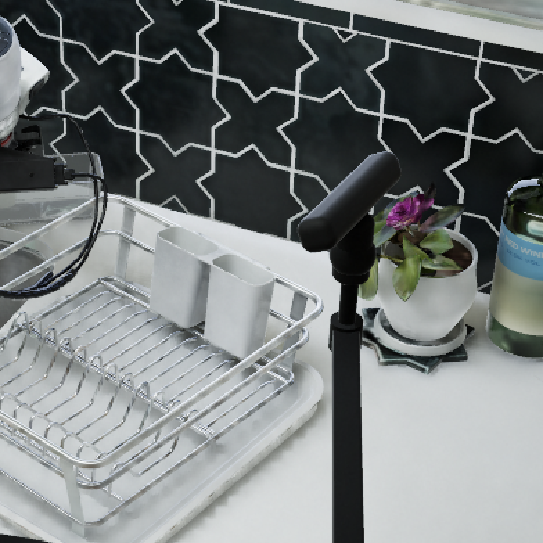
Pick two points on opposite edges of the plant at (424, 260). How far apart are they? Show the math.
Actual size ≈ 10.8 cm
Opposite edges: (381, 251), (475, 272)
Apparent size = √((475 − 381)² + (272 − 251)²) = 96 px
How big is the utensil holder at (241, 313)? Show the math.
Actual size ≈ 15.0 cm
Opposite edges: (154, 262), (268, 319)
Apparent size = √((268 − 154)² + (319 − 262)²) = 127 px
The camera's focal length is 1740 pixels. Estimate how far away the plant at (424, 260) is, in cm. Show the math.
Distance = focal length × actual size / apparent size = 1740 × 10.8 / 96 = 195.8 cm
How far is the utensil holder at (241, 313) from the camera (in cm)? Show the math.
Distance = focal length × actual size / apparent size = 1740 × 15.0 / 127 = 205.5 cm
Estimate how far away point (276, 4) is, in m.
2.04
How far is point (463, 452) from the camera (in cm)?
188.4
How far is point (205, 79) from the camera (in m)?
2.14
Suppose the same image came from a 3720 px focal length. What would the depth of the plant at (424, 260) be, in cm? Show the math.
Distance = focal length × actual size / apparent size = 3720 × 10.8 / 96 = 418.5 cm
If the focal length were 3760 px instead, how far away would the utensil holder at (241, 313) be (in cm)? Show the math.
Distance = focal length × actual size / apparent size = 3760 × 15.0 / 127 = 444.1 cm
